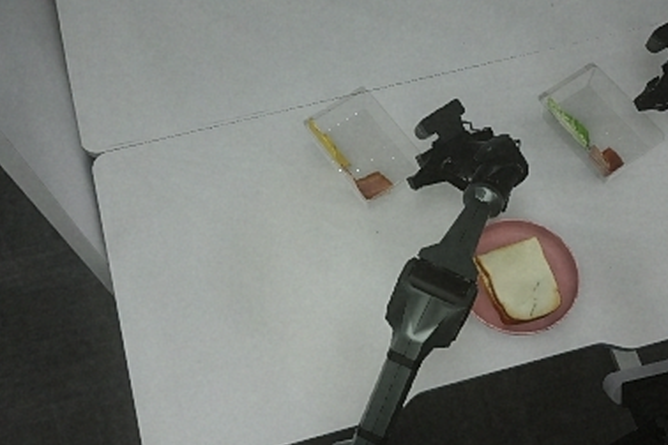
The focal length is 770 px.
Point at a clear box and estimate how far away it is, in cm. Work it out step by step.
Location: (396, 152)
Opposite edges: (332, 103), (401, 190)
Size in the image = √((401 − 332)² + (190 − 103)²) = 111 px
Actual size ≈ 19.9 cm
Depth = focal length × actual size / size in the image = 770 × 19.9 / 111 = 138.0 cm
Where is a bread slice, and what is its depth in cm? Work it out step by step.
Location: (539, 295)
Opposite edges: (505, 246), (536, 319)
Size in the image = √((536 − 505)² + (319 − 246)²) = 79 px
Actual size ≈ 13.4 cm
Depth = focal length × actual size / size in the image = 770 × 13.4 / 79 = 130.6 cm
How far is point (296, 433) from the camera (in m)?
1.216
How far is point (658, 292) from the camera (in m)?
1.304
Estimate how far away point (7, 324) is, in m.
2.055
